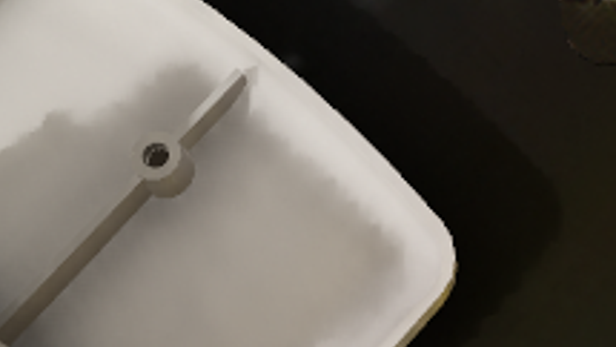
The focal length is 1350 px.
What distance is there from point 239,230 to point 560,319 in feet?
0.13

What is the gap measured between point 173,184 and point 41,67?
0.088ft

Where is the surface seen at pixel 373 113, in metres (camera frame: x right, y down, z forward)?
(0.008, -0.008, 0.170)

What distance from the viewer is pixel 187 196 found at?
0.17 metres

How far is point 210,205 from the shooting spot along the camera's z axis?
16.6 cm

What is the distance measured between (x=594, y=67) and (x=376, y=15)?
0.094 ft

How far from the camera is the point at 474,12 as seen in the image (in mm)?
172

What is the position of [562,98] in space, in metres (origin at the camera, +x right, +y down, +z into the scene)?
(0.031, -0.009, 0.165)

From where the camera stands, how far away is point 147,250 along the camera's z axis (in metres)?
0.17

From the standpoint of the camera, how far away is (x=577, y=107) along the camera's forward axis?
0.541 feet

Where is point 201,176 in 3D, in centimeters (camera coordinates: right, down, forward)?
(-1.3, 0.0, 16.8)

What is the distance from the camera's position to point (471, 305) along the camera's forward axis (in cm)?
15.9

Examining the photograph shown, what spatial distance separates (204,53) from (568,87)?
46 millimetres

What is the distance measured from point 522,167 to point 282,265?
3.2 centimetres

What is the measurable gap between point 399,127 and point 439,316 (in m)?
0.03

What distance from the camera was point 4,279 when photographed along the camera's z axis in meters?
0.17

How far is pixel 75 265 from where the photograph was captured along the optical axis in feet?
0.54

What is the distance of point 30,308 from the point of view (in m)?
0.16
